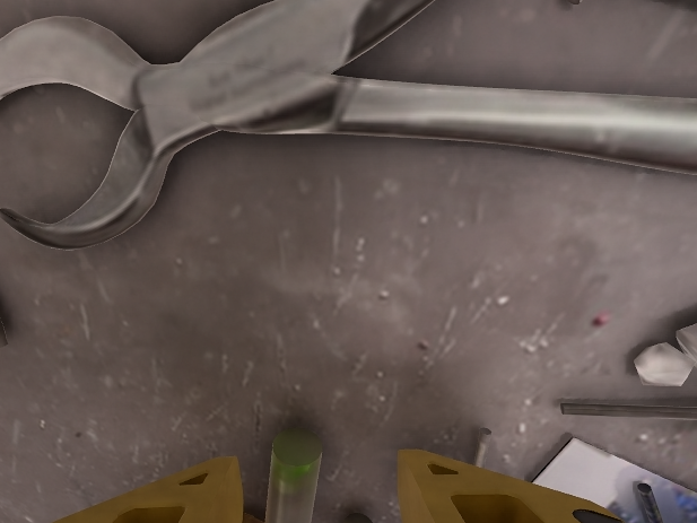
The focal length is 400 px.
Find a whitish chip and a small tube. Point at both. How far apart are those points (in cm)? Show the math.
Whitish chip: at (650, 362), depth ≈ 7.5 cm
Small tube: at (299, 455), depth ≈ 8.8 cm
Offset in the image plane ≈ 6.9 cm
Depth offset = 8.8 − 7.5 = 1.3 cm
Distance = √(offset in the image plane² + depth offset²) = √(6.9² + 1.3²) = 7.0 cm
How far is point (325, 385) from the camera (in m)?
0.092
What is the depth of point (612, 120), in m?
0.058
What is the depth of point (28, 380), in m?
0.106
